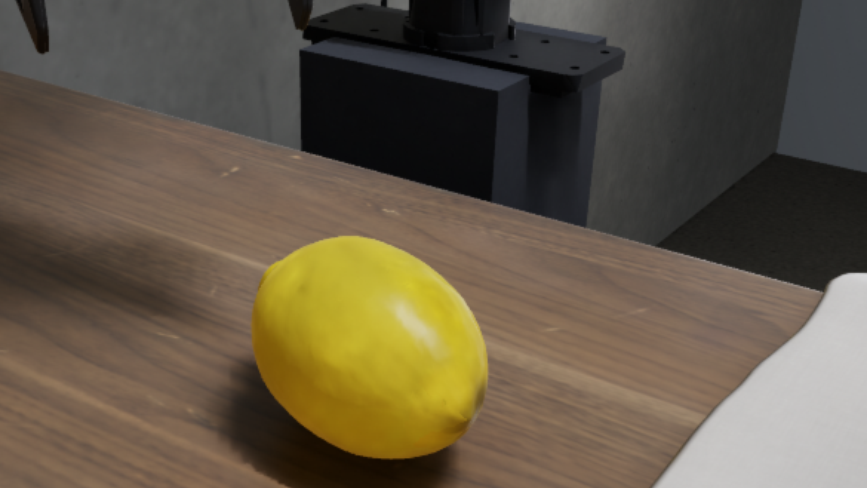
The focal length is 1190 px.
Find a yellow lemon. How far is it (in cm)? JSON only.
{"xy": [418, 358], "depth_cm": 31.2}
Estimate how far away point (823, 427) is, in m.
0.359
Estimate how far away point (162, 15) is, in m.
1.209
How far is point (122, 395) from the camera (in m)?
0.379
